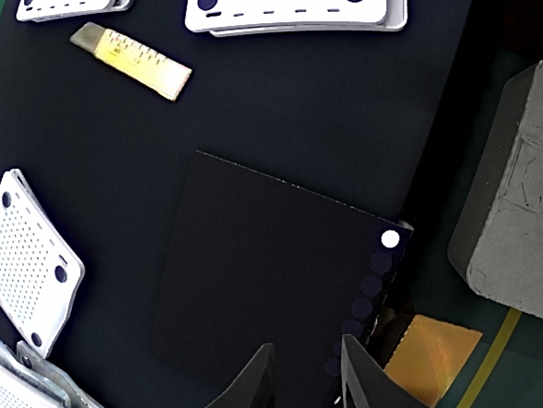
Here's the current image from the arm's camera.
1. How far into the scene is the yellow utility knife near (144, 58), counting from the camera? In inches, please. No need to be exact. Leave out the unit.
8
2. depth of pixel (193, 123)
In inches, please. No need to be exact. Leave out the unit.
8
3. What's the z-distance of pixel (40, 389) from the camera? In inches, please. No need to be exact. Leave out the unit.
8
